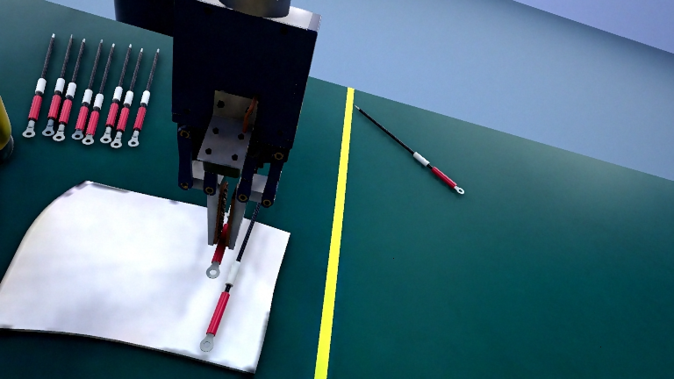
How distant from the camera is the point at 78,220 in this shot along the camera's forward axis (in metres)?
0.396

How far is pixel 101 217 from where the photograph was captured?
0.405 meters

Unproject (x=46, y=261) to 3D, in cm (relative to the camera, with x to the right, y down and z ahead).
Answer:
(-24.4, 6.0, 36.2)

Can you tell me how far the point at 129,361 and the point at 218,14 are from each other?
0.263m

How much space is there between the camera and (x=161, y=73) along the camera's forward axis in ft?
1.913

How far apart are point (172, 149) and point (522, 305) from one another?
16.85 inches

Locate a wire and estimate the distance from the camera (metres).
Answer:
(82, 117), 0.480 metres

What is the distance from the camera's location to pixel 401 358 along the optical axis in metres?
0.393

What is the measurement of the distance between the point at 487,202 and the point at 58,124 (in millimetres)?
526

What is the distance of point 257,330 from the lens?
0.370m

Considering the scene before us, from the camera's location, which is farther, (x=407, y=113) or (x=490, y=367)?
(x=407, y=113)

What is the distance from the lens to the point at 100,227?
397 millimetres

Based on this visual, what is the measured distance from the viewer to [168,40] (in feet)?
2.098

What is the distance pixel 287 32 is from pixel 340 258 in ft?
0.861

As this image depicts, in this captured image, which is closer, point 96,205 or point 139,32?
point 96,205

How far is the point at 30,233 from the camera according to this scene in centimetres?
37.5

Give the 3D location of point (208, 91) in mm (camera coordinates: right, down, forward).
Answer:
(-81, -61, 271)

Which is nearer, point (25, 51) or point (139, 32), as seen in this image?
point (25, 51)
